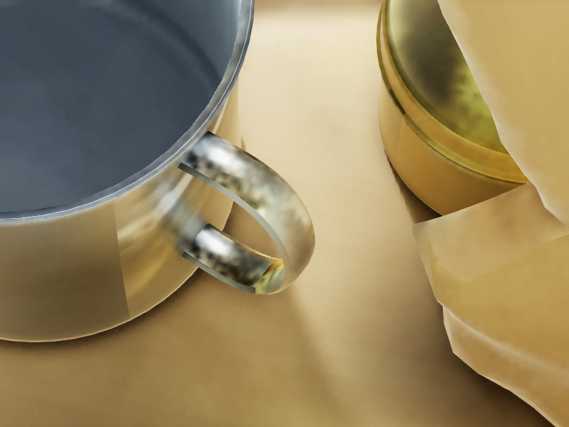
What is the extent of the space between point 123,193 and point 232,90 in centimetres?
4.1

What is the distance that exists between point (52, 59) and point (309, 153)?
6.6 centimetres

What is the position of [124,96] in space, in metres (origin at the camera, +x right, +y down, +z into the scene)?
(-0.038, -0.028, 0.532)

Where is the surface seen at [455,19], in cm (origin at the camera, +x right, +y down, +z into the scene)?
(2.9, -3.3, 38.3)

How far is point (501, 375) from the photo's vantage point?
1.553ft

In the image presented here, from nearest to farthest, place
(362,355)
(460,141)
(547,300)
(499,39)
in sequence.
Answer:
1. (499,39)
2. (547,300)
3. (460,141)
4. (362,355)

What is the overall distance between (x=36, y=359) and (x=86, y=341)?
0.01 meters

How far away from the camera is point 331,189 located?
52.7 cm

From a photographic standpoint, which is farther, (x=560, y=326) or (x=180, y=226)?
(x=180, y=226)

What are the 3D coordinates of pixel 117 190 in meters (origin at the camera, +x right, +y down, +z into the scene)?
(-0.032, -0.004, 0.432)

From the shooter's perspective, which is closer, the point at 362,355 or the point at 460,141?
the point at 460,141

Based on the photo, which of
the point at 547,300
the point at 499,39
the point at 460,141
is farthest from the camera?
the point at 460,141

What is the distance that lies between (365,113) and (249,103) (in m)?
0.03

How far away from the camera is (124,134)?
1.735ft

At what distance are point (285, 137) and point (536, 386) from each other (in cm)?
9.7

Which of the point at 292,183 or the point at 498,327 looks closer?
the point at 498,327

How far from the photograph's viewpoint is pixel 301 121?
0.53 metres

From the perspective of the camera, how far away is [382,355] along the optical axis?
512mm

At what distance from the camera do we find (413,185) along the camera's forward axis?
0.52 metres

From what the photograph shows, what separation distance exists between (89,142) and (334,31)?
66mm

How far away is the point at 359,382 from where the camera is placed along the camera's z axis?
0.51 metres

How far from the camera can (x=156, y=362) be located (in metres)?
0.51

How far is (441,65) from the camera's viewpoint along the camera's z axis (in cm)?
48.3
